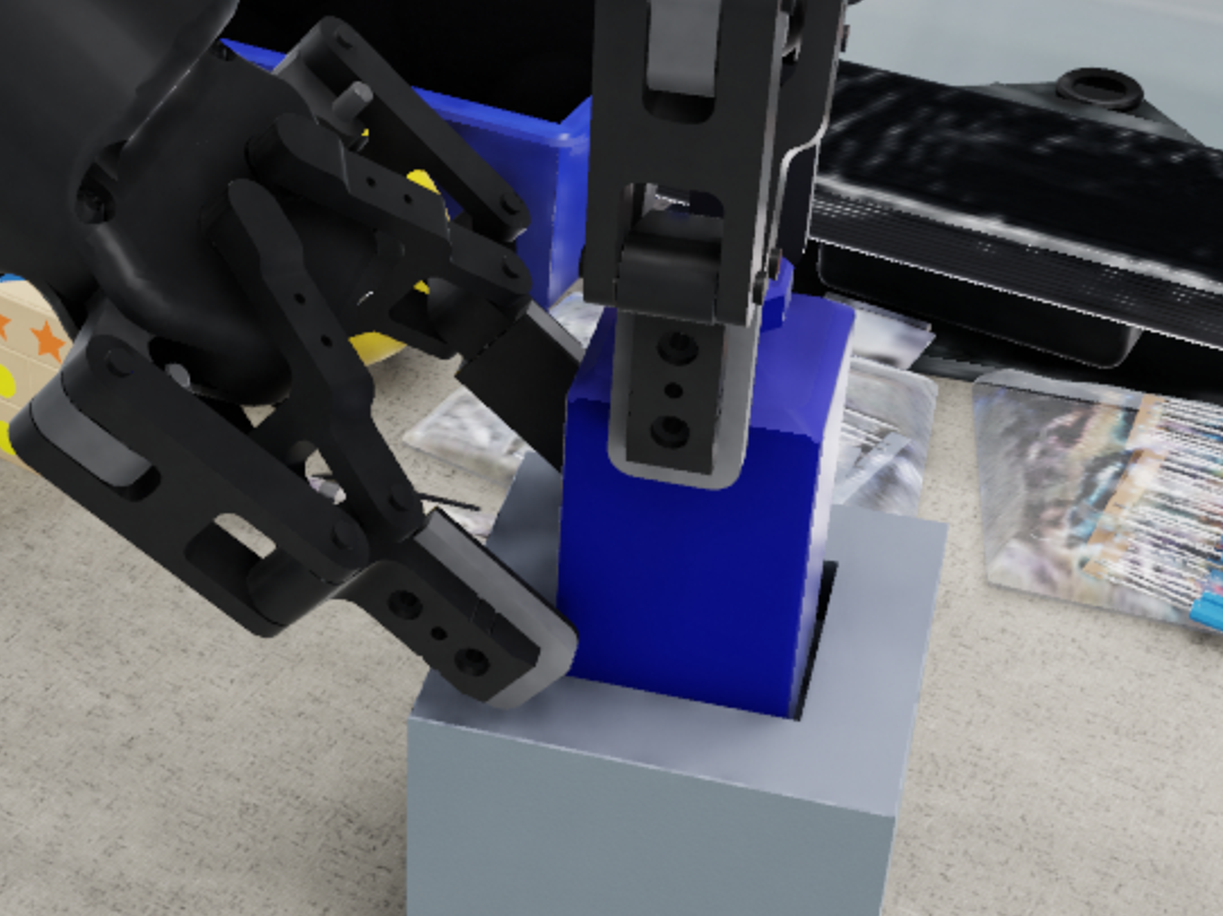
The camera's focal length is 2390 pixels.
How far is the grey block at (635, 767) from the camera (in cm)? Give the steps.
True size: about 8.9 cm
Endpoints: (407, 727), (899, 814)
Size in pixels = sqrt((899 - 407)^2 + (814 - 727)^2) = 500 px
Distance from the camera = focal length * true size / size in pixels = 2390 * 8.9 / 500 = 42.5 cm
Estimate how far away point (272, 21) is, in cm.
72.4
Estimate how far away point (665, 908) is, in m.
0.443
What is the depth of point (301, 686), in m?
0.558
